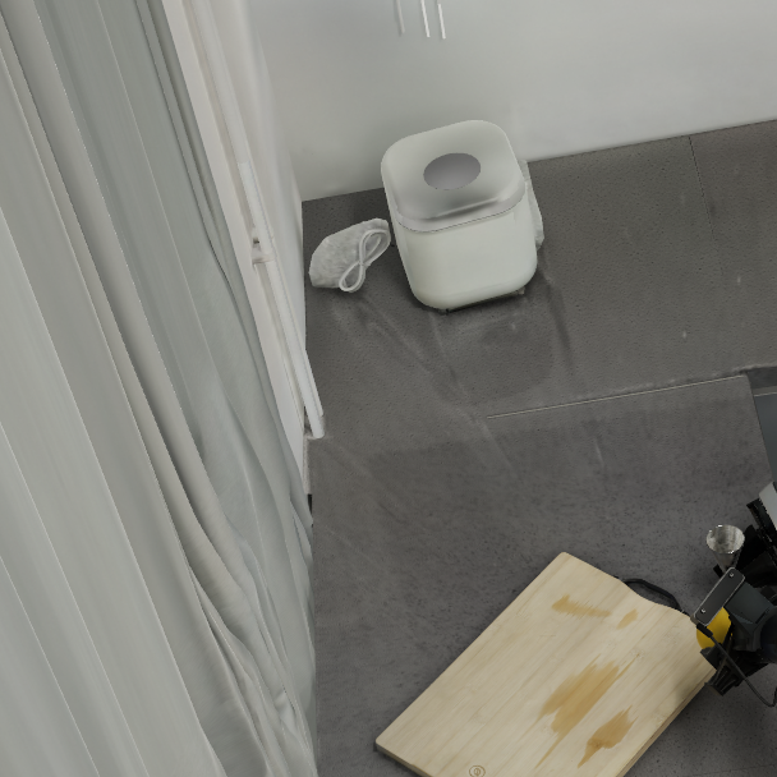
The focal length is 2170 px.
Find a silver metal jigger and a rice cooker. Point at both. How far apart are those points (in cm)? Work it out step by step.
Silver metal jigger: pixel (722, 545), depth ≈ 268.7 cm
Rice cooker: pixel (455, 215), depth ≈ 308.6 cm
Gap in the image plane ≈ 55.2 cm
Depth gap = 308.6 − 268.7 = 39.9 cm
Straight-line distance = √(gap in the image plane² + depth gap²) = √(55.2² + 39.9²) = 68.1 cm
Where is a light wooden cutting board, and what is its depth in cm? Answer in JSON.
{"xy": [564, 715], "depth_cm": 264.8}
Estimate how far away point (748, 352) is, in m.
3.044
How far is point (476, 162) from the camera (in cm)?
314.2
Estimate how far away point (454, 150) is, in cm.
317.4
